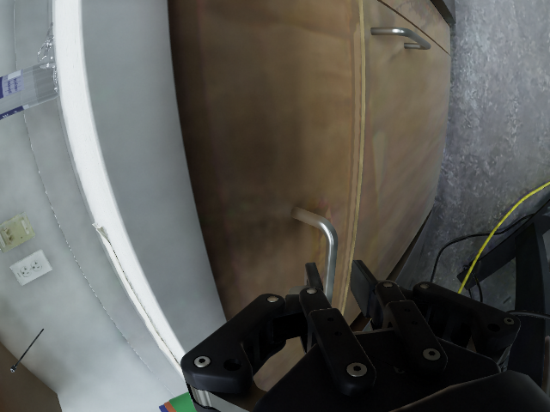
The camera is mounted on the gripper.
- The cupboard door at 391,196 or the spot at pixel 33,263, farther from camera?
= spot at pixel 33,263
- Along the viewing direction, how far away is the spot at pixel 483,164? I need it in millimetres. Digits only.
= 635
- The cupboard door at 391,196 to the spot at pixel 425,145, how far? I need it in millimetres. Digits only.
= 187
- From this vantage point, how far off is the spot at pixel 312,254? I need it in millimetres. Digits only.
= 222
- How far does the camera sit from the spot at pixel 181,344? I need it in millimetres. Digits only.
= 114
- Tell me the distance between the camera and the spot at pixel 425,145. I need it in millimetres. Digits only.
= 434
- The spot at pixel 415,12 is how far from the spot at pixel 483,164? I need it in millimetres. Digits only.
= 600
